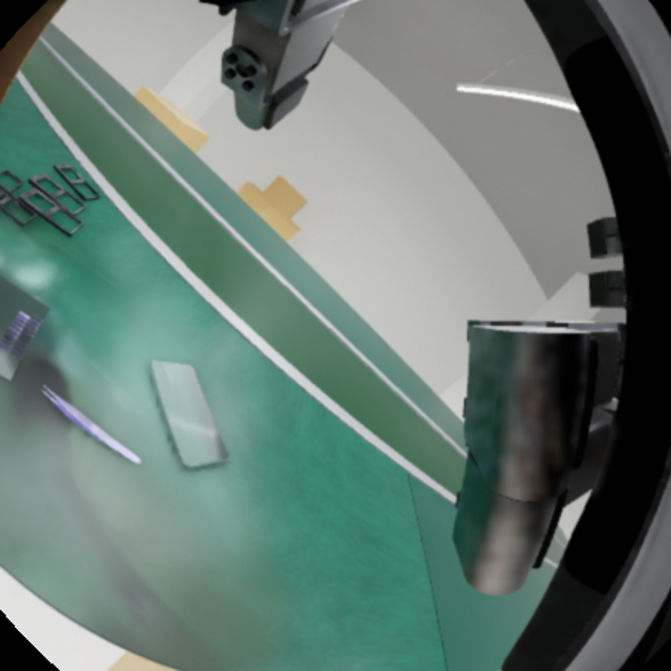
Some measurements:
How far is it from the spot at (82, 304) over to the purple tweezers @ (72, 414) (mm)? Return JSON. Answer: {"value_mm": 167}
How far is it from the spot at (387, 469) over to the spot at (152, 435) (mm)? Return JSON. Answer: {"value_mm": 525}
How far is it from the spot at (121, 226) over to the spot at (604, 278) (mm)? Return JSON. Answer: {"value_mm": 685}
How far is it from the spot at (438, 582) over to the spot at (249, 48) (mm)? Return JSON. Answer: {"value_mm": 723}
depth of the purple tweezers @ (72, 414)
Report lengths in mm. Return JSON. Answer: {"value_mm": 209}
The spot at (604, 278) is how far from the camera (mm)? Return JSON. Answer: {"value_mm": 132}
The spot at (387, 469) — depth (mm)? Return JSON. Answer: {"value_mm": 653}
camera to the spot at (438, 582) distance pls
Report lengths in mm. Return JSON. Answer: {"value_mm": 443}
